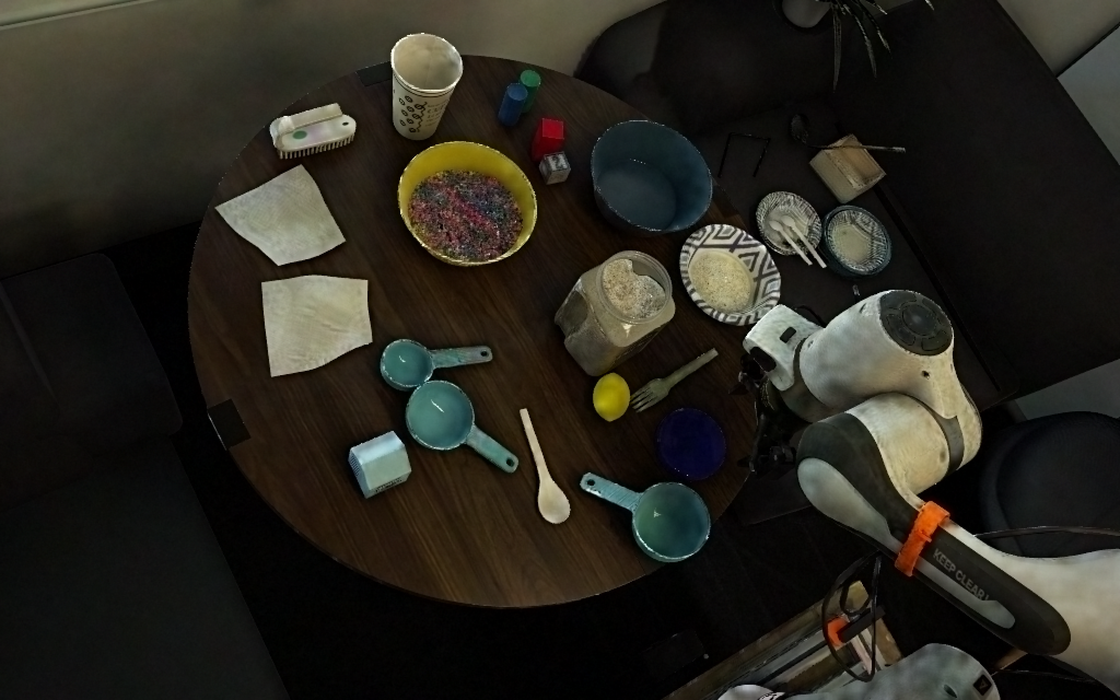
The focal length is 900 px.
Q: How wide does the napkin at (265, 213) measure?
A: 10.5 cm.
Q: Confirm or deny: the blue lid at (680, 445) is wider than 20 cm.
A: No.
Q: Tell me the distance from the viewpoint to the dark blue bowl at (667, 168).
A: 128.6 cm.
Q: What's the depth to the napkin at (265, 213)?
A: 111.0 cm.
